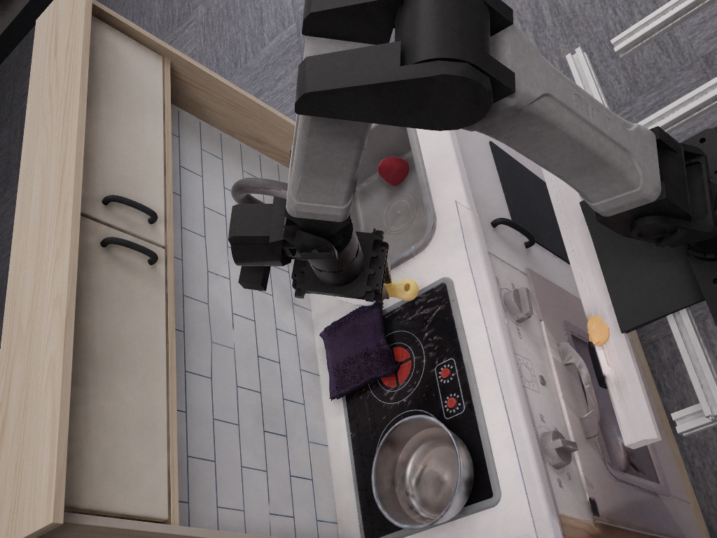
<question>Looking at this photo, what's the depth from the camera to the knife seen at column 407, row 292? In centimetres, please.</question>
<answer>94.6 cm.</answer>
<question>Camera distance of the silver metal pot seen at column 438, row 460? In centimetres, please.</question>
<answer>89.6 cm.</answer>
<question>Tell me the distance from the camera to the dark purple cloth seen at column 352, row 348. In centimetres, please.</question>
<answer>102.1 cm.</answer>
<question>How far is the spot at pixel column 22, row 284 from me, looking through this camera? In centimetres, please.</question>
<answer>75.8 cm.</answer>
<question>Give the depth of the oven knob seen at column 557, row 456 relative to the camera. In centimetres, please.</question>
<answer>85.7 cm.</answer>
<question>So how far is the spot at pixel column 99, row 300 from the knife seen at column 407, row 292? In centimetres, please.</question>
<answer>35.2 cm.</answer>
